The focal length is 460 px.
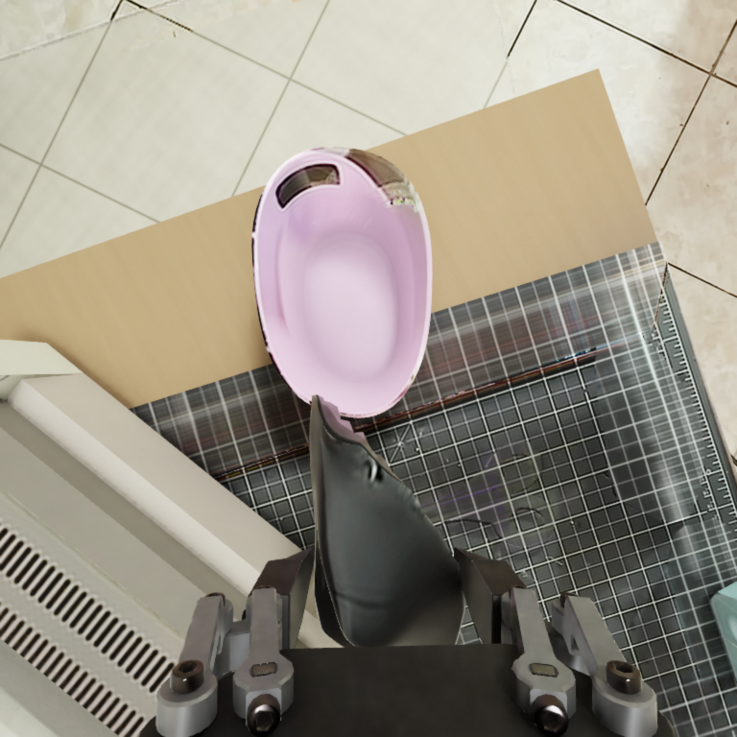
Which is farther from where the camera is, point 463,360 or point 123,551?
point 463,360

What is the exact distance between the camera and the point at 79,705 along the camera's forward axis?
0.747 ft

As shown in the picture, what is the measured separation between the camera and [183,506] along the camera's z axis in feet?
0.891

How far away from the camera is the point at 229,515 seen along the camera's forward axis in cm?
29.6

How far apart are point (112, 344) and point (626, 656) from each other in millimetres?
432

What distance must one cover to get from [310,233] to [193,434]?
0.542 feet

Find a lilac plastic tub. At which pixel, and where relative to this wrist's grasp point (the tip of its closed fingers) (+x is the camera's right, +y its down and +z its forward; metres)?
(371, 332), offset (-0.004, -0.104, 0.133)

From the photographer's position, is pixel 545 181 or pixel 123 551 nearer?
pixel 123 551

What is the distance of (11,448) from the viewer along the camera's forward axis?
24.1 cm

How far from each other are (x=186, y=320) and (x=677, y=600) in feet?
1.333

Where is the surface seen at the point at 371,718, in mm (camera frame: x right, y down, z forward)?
(1, 63, 83)

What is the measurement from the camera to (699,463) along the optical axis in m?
0.331

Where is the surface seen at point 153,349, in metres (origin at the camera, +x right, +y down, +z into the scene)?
(-0.157, -0.014, 0.336)

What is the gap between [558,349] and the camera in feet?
1.089

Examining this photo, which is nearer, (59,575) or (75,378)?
(59,575)

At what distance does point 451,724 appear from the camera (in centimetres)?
8.1

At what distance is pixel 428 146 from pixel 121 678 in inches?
14.55

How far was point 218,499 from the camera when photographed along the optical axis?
30.3 cm
